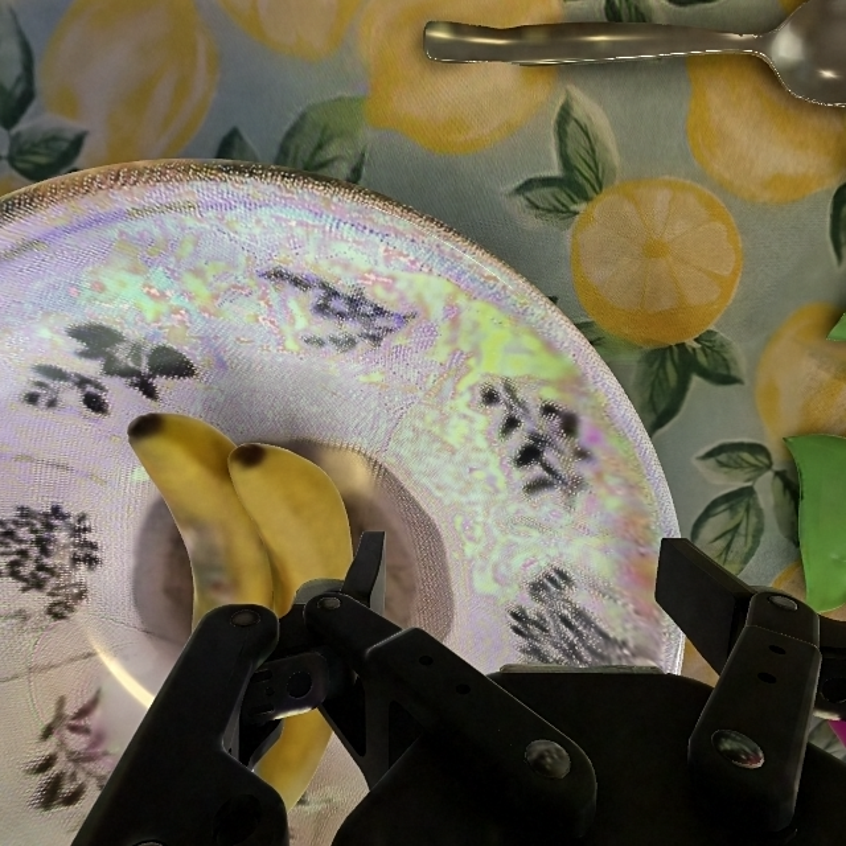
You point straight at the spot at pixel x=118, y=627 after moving 180 millimeters to the left and 72 millimeters down.
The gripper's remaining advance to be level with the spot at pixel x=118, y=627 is 61 millimeters.
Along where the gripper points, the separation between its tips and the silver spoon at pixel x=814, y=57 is 83 millimeters.
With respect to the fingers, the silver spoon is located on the right.
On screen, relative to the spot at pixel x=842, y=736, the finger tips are higher.
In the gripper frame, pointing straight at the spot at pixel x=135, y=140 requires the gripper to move up.
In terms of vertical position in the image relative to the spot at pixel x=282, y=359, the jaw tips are further down.
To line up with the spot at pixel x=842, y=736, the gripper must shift right.
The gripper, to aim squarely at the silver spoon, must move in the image up.
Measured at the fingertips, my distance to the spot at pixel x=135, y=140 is 231 millimeters.
